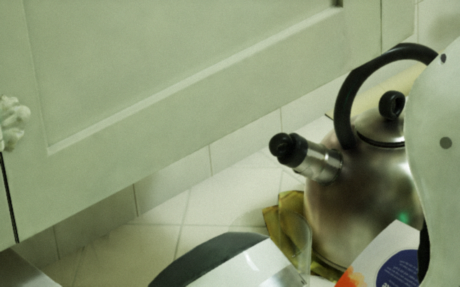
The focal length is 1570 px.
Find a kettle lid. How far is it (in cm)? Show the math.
Pixel: (391, 111)
Endpoints: (379, 144), (380, 97)
Size in the image = √((380 - 379)² + (144 - 97)²) = 47 px
True size ≈ 5.1 cm
Depth = focal length × true size / size in the image = 1570 × 5.1 / 47 = 170.4 cm
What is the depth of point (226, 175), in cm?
188.5
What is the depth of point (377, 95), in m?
1.997
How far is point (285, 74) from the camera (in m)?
1.397
